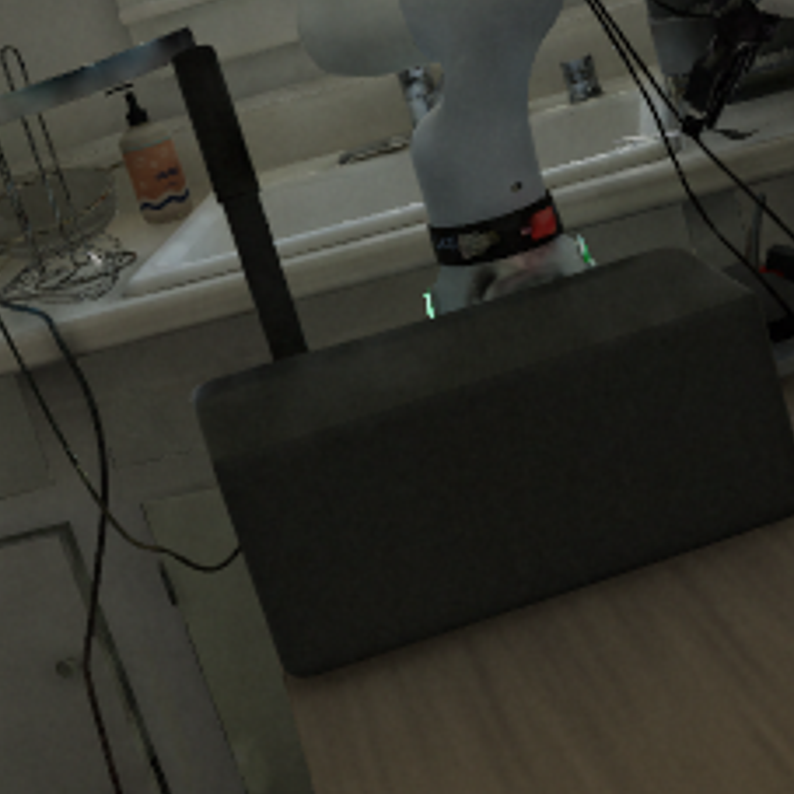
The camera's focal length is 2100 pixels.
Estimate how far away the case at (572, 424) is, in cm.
149.3
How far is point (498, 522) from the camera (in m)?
1.498
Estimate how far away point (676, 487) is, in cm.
152.2
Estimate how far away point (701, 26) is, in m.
2.342
